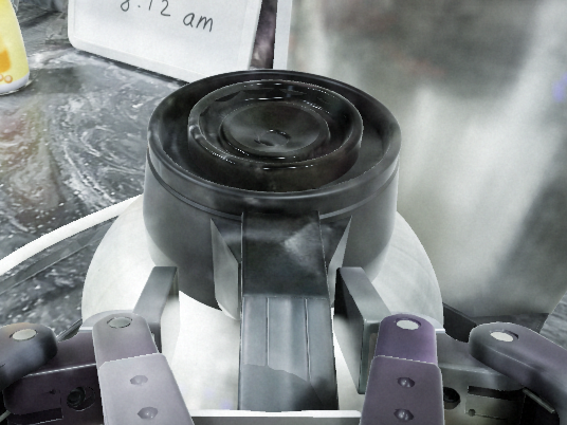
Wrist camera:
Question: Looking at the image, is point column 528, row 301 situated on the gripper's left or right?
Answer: Right

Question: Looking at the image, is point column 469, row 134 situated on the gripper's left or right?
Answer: Right

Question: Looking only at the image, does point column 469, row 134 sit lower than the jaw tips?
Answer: No

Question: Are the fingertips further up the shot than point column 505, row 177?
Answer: No

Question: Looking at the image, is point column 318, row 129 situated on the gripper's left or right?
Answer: Right

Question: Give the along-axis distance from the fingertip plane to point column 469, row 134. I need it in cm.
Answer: 10.0cm

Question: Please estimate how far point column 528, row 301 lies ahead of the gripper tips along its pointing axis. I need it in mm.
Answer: 119mm

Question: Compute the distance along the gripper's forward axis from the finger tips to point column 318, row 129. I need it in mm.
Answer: 39mm

